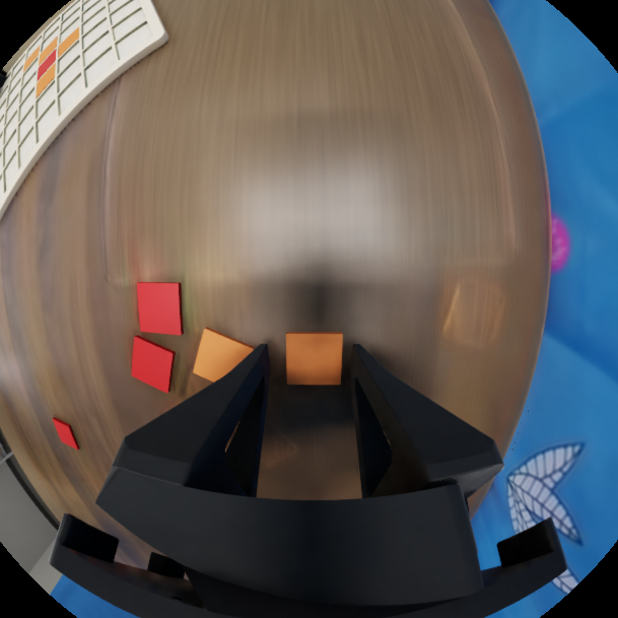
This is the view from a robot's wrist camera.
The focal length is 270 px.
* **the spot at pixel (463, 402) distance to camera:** 0.130 m.
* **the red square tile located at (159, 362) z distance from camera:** 0.124 m.
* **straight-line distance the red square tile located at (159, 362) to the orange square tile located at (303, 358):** 0.077 m.
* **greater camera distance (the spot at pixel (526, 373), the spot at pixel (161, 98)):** The spot at pixel (526, 373).
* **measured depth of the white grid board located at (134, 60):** 0.087 m.
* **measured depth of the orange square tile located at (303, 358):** 0.122 m.
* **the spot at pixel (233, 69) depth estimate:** 0.096 m.
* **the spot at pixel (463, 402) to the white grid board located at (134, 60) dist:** 0.290 m.
